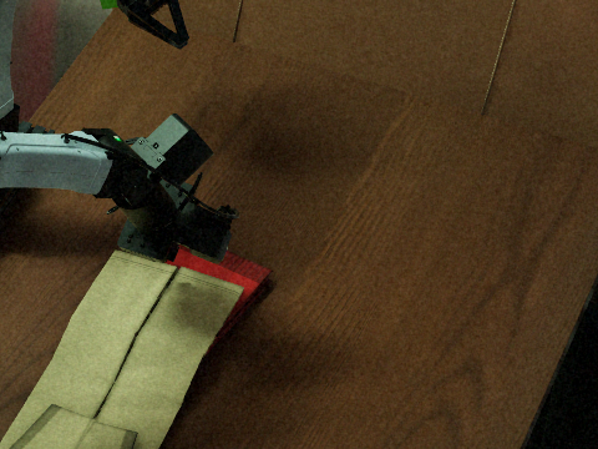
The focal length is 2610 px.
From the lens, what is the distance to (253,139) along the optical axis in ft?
11.72

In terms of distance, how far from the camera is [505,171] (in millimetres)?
3562

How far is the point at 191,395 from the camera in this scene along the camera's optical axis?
3188 millimetres

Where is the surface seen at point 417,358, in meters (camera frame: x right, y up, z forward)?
(0.149, -0.168, 3.269)

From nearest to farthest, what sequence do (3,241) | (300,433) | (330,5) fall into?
(300,433)
(3,241)
(330,5)

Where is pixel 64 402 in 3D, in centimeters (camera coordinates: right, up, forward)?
(-28.3, -21.4, 314.9)

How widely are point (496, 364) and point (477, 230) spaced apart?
0.840 feet

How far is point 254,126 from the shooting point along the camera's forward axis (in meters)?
3.59

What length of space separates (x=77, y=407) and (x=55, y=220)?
0.35 metres

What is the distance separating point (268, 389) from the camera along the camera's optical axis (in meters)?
3.21

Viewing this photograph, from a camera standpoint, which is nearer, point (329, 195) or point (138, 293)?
point (138, 293)

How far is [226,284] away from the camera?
3.31 meters

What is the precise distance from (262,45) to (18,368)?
736 mm

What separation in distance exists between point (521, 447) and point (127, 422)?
1.567ft

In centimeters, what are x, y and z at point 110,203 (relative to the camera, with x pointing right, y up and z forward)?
(-24.9, 2.7, 344.6)

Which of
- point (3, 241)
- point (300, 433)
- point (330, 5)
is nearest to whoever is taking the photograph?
point (300, 433)

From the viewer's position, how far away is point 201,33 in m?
3.75

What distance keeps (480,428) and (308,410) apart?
0.21 m

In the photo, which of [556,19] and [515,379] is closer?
[515,379]

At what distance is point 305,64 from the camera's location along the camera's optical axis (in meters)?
3.71

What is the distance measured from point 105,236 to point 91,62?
0.37 meters

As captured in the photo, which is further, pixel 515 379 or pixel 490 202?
pixel 490 202

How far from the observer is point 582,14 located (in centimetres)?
349.1
